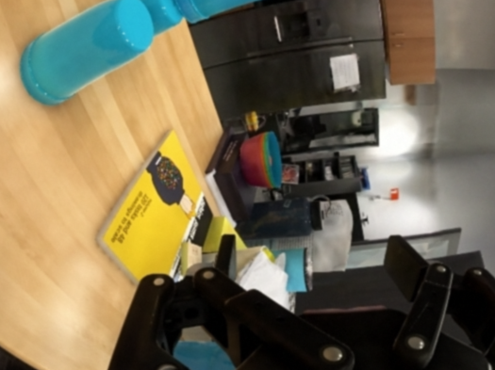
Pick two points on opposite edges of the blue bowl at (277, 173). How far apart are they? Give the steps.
True size ~ 12.5 cm
Edges: (270, 131), (277, 187)
Apparent size = sqrt((277 - 270)**2 + (187 - 131)**2) = 56 px
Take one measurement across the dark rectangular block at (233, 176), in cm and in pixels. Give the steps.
True size ~ 18.0 cm
Edges: (228, 141), (241, 220)
Apparent size = sqrt((241 - 228)**2 + (220 - 141)**2) = 80 px
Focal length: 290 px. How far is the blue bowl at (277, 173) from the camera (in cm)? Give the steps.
Depth = focal length * true size / apparent size = 290 * 12.5 / 56 = 64.7 cm
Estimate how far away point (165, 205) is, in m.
0.39
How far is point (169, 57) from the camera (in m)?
0.44
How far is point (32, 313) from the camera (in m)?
0.17
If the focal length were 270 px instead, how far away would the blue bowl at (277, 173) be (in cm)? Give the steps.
Depth = focal length * true size / apparent size = 270 * 12.5 / 56 = 60.3 cm
